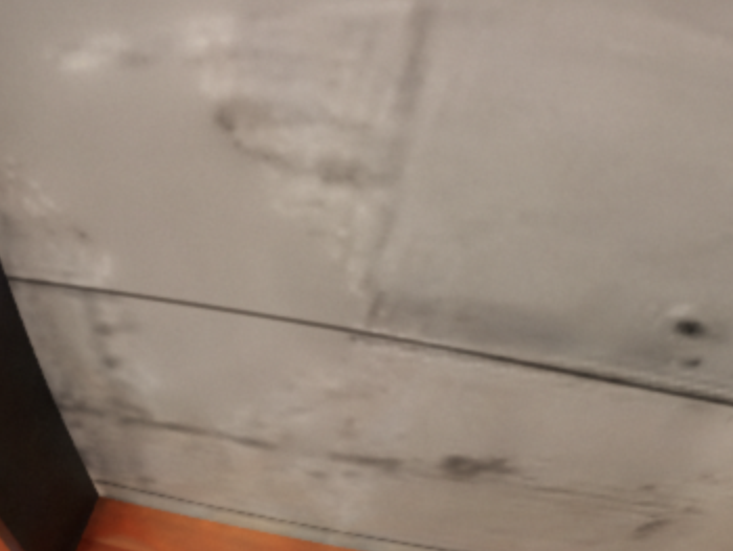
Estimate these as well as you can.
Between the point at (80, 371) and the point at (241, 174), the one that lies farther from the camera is the point at (80, 371).
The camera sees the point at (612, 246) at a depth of one hundred nine millimetres.
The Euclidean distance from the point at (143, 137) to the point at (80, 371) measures eighty-four millimetres.
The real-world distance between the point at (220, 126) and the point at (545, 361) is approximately eighty-five millimetres.
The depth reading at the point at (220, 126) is one hundred two millimetres.
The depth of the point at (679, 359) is one hundred twenty-five millimetres.
